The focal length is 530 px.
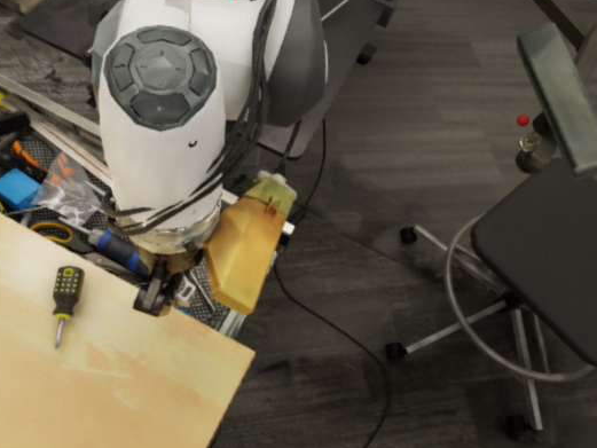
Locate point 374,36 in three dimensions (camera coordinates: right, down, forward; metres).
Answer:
(0.318, -0.792, 2.234)

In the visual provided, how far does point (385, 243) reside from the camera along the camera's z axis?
5.857 ft

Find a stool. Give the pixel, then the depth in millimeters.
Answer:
(564, 249), 1296 millimeters

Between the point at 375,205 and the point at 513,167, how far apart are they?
60.5cm

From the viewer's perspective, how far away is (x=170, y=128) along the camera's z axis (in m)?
0.317

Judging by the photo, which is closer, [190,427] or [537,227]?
[190,427]

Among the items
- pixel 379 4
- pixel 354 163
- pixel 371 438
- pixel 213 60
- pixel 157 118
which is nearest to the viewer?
pixel 157 118

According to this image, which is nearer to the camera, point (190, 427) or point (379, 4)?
point (190, 427)

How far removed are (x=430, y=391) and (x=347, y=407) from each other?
257 millimetres

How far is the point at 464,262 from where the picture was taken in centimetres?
164.5

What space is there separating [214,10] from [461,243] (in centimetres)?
159.5

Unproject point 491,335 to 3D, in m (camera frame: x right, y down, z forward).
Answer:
(0.602, 0.347, 1.711)

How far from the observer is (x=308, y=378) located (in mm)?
1531

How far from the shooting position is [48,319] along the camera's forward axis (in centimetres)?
61.9

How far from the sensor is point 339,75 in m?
1.087

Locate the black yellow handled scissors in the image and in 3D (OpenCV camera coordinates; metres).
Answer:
[77, 243], at (-0.330, 0.029, 0.783)

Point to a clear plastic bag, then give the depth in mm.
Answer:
(70, 180), 814 mm

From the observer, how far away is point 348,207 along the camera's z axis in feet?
5.970

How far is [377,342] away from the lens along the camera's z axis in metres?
1.624

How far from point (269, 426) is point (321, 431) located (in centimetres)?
14.2
